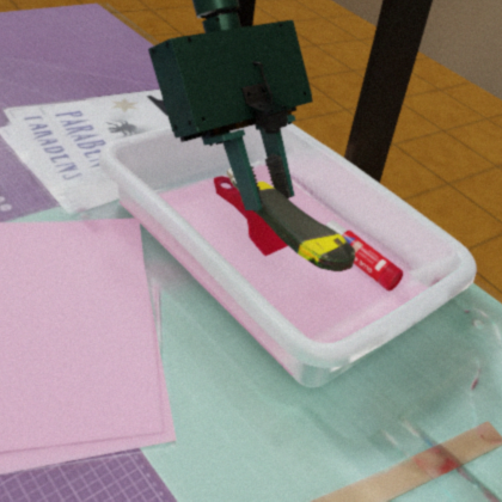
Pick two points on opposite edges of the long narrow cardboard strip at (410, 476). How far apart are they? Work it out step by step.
Physical span ≈ 2.6 cm
Endpoints: (403, 460), (415, 487)
Span in the image = sqrt((415 - 403)^2 + (487 - 460)^2) = 30 px
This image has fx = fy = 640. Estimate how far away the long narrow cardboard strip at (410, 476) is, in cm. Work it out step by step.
Distance = focal length * physical span / span in the image = 640 * 2.6 / 30 = 55.5 cm
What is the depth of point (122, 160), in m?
0.79
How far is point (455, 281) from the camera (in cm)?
68.5
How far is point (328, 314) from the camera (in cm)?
70.2
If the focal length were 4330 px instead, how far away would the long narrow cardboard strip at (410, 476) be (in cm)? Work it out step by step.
Distance = focal length * physical span / span in the image = 4330 * 2.6 / 30 = 375.3 cm
